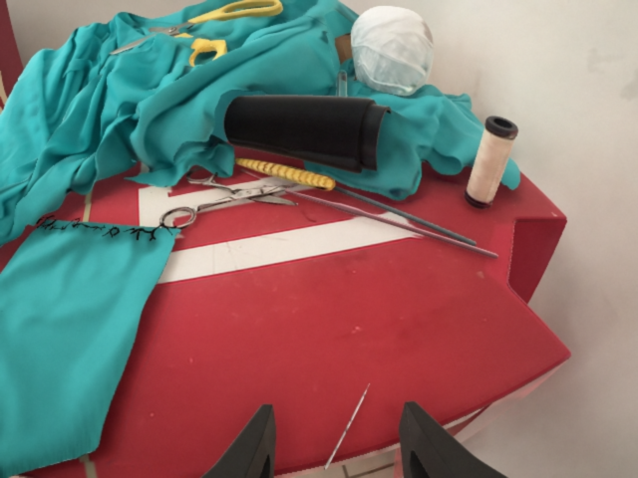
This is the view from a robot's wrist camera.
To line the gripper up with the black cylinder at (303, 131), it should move two centimetres to the left and eight centimetres up.
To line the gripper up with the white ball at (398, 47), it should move six centimetres to the right and sixteen centimetres up.
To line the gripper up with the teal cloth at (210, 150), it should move eight centimetres to the left and seven centimetres up.
